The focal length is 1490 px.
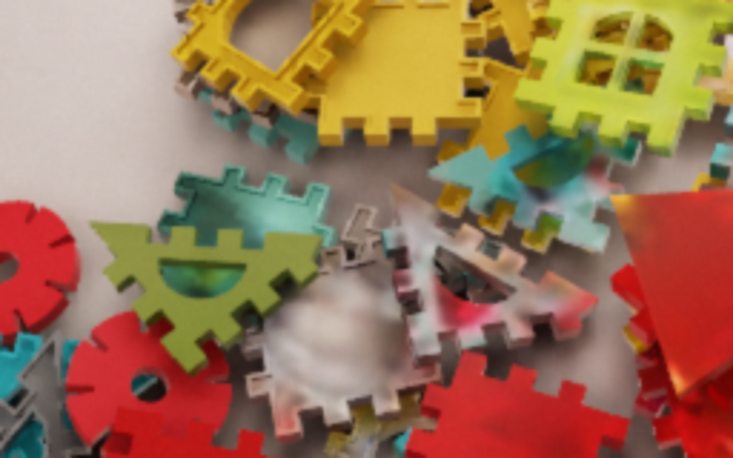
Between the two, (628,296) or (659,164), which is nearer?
(628,296)

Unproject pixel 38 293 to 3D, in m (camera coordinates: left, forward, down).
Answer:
(0.094, 0.427, 0.018)

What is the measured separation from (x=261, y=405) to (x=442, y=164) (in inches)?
3.28

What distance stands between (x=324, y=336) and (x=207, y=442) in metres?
0.043

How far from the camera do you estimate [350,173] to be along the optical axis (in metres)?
0.439

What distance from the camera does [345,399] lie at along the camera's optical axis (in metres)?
0.392

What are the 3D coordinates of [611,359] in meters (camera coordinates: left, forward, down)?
(-0.065, 0.400, 0.035)

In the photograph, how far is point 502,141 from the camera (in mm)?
424

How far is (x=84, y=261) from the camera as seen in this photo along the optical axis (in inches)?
17.22

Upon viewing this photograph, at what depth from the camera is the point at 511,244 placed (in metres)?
0.420

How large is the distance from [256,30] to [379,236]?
0.076 meters

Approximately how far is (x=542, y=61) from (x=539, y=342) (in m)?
0.077

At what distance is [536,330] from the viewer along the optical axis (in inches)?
16.03

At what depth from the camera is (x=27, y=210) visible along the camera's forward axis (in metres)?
0.441

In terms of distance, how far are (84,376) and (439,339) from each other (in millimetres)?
95

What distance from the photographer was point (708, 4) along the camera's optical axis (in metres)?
0.399

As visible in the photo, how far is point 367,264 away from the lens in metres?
0.412

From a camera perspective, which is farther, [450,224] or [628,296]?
[450,224]

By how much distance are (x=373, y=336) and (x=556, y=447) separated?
5.9cm

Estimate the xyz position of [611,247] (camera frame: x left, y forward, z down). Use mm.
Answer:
(-68, 415, 5)
